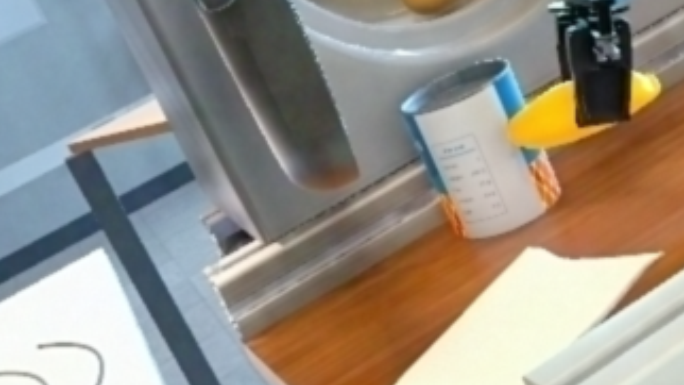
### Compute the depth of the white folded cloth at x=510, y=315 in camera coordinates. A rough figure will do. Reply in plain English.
The depth of the white folded cloth at x=510, y=315 is 0.43 m.

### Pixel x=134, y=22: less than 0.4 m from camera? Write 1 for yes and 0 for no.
0

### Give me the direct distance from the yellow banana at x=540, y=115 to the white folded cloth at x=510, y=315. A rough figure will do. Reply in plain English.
The yellow banana at x=540, y=115 and the white folded cloth at x=510, y=315 sit about 0.11 m from each other.

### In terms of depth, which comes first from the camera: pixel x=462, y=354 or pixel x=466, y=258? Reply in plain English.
Weighing pixel x=462, y=354 against pixel x=466, y=258 for camera distance, the nearer is pixel x=462, y=354.

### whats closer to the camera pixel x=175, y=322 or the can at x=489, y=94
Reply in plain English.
Out of pixel x=175, y=322 and the can at x=489, y=94, closest to the camera is the can at x=489, y=94.

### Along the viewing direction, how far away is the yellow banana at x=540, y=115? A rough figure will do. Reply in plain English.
From the look of it, the yellow banana at x=540, y=115 is 0.48 m from the camera.

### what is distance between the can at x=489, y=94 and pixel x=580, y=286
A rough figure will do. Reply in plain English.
The real-world distance between the can at x=489, y=94 and pixel x=580, y=286 is approximately 0.12 m.

